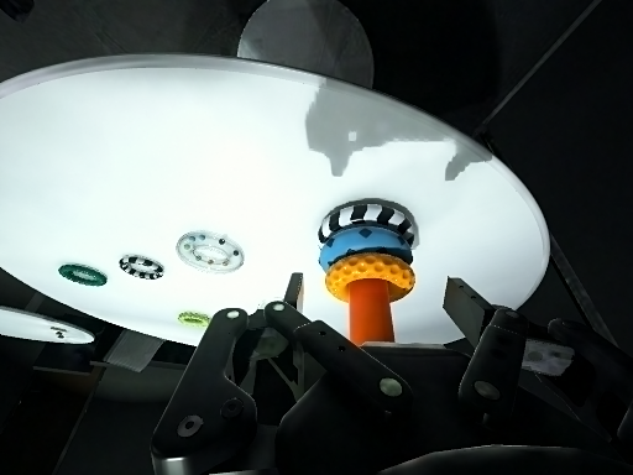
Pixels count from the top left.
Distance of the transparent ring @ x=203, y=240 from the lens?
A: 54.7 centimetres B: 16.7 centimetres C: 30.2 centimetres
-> C
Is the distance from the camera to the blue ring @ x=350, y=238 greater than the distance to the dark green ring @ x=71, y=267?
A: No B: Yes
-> A
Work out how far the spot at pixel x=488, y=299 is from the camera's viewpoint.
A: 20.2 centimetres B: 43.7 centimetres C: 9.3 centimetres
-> B
